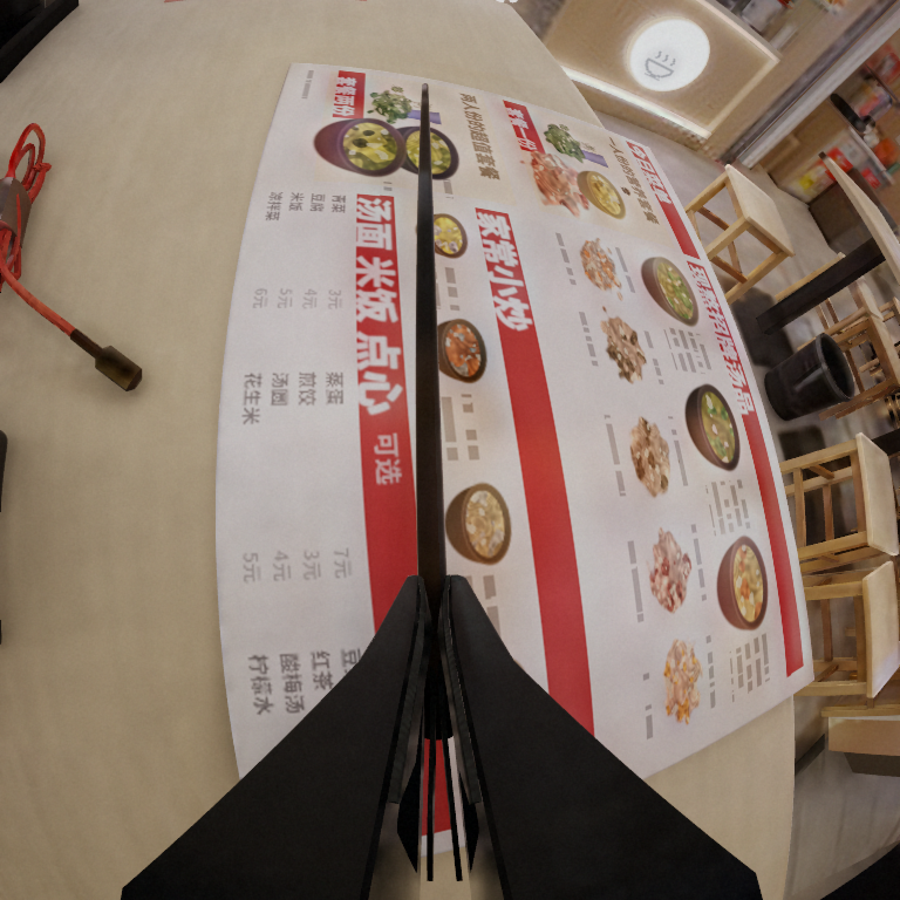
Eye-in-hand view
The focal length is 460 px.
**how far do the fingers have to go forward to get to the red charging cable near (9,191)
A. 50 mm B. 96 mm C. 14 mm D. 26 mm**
B

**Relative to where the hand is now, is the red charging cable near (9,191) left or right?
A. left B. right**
A

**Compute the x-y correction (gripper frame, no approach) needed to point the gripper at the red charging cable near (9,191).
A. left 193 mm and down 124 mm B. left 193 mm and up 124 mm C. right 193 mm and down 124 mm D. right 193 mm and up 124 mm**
B

